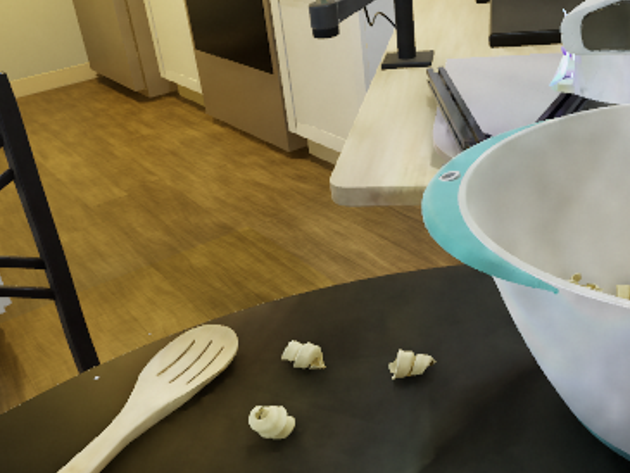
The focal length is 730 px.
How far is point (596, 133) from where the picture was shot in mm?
520

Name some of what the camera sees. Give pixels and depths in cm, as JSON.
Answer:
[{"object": "wooden spatula", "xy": [151, 397], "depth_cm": 53.1}]

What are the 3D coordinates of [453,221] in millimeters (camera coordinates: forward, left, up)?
(403, -77, 8)

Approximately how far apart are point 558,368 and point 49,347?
6.038 feet

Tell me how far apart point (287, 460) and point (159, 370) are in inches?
5.50

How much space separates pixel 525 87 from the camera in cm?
98.9

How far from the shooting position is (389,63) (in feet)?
3.843

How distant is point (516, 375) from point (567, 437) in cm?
6.7

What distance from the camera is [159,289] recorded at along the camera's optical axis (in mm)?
2214

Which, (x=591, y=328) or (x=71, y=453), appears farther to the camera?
(x=71, y=453)

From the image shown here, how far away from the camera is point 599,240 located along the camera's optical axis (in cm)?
53.0

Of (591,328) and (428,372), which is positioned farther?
(428,372)

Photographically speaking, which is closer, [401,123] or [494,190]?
[494,190]

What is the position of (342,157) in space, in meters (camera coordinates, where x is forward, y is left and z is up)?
(0.879, -0.034, 0.094)

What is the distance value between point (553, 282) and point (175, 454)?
28.6cm

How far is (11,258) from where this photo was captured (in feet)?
3.227

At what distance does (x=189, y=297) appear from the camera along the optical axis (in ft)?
7.051

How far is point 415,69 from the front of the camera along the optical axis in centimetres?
115.4
